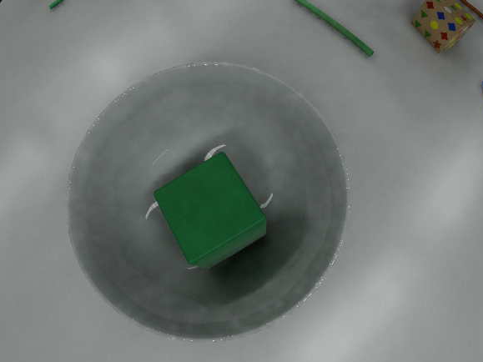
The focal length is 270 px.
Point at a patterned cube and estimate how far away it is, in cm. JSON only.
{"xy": [435, 17], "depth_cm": 21.0}
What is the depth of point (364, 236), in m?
0.204
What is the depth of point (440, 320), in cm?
18.6
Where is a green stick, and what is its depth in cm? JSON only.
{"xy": [354, 41], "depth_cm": 23.6}
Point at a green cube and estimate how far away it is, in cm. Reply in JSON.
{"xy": [196, 203], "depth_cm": 15.1}
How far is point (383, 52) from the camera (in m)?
0.239
